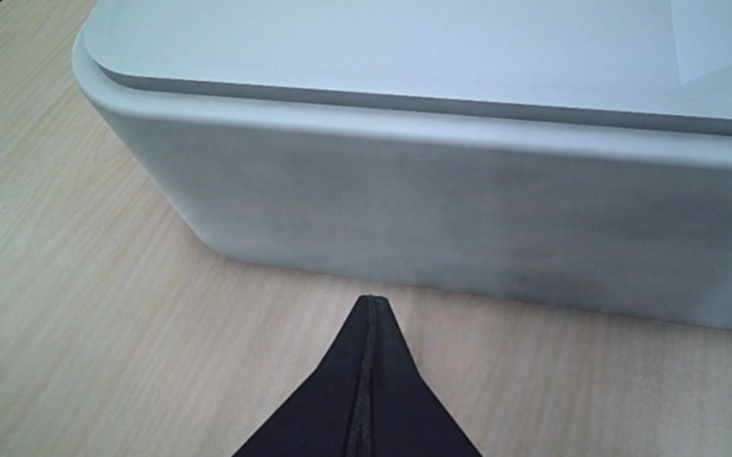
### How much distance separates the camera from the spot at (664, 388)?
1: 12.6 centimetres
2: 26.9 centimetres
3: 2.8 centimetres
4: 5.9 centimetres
1: 12.6 centimetres

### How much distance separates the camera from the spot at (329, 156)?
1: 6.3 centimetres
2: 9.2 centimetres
2: 9.2 centimetres

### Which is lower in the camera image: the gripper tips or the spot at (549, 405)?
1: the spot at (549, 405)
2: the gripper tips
1: the spot at (549, 405)

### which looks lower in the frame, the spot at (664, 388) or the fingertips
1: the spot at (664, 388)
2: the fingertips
1: the spot at (664, 388)

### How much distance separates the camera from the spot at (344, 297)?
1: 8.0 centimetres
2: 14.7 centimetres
2: 14.7 centimetres

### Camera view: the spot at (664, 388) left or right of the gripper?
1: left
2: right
2: right

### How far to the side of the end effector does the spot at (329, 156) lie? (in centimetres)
Left by 1.0 centimetres

